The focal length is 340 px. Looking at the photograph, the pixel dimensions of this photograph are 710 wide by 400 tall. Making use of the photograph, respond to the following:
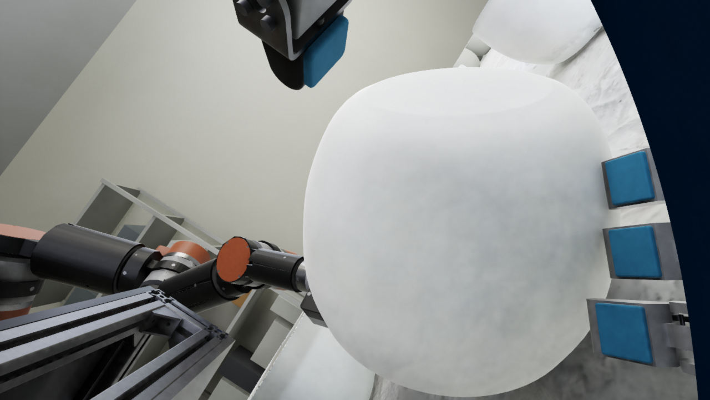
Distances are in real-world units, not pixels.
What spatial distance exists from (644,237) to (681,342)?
42 mm

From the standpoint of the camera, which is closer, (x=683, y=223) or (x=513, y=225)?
(x=683, y=223)

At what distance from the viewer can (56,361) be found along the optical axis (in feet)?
0.896

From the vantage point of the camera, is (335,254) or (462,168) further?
(335,254)

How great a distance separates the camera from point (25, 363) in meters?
0.239

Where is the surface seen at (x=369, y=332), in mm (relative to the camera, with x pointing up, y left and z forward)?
(-78, -8, 198)

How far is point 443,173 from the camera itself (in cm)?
15.9

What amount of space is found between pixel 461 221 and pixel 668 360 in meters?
0.096

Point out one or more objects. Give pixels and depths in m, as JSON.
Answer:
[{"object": "white rounded container", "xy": [447, 254], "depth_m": 0.161}]

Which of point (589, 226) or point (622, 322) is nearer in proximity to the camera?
point (622, 322)

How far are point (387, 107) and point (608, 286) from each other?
16.8 cm

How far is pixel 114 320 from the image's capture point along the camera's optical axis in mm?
330

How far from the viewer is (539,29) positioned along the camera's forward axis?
548 millimetres

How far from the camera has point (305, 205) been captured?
23.6 centimetres

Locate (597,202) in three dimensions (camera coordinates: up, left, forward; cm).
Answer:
(-0.1, -12.1, 16.9)

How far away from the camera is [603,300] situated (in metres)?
0.155

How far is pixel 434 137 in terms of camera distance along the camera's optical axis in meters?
0.165
